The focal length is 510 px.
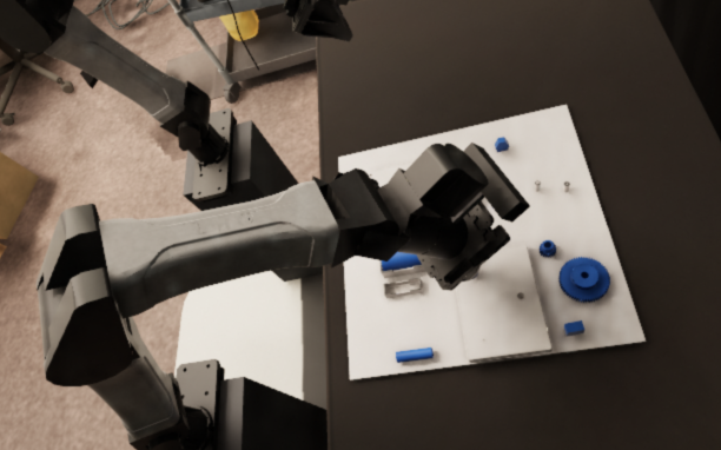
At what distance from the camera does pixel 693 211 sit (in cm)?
68.3

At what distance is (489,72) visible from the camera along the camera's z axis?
0.889 meters

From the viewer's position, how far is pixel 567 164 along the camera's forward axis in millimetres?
760

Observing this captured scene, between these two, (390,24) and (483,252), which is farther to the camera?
(390,24)

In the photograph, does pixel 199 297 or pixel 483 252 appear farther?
pixel 199 297

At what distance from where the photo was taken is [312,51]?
2.020 meters

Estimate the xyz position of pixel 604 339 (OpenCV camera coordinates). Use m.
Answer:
(0.308, 0.145, 0.637)

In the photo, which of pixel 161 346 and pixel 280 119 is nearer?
pixel 161 346

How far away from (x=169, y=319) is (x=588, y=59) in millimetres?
1532

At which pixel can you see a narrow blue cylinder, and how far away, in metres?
(425, 353), 0.679 metres

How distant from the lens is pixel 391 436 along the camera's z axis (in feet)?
2.178

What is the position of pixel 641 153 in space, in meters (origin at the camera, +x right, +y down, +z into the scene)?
(0.411, -0.104, 0.741)

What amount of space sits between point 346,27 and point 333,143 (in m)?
0.258

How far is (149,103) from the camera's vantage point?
0.813 m

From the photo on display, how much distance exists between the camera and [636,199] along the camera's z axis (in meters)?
0.713

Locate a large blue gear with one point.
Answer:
(599, 280)

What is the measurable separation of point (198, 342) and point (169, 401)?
0.821 meters

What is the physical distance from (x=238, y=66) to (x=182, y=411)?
71.23 inches

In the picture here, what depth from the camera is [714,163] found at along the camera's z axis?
2.311ft
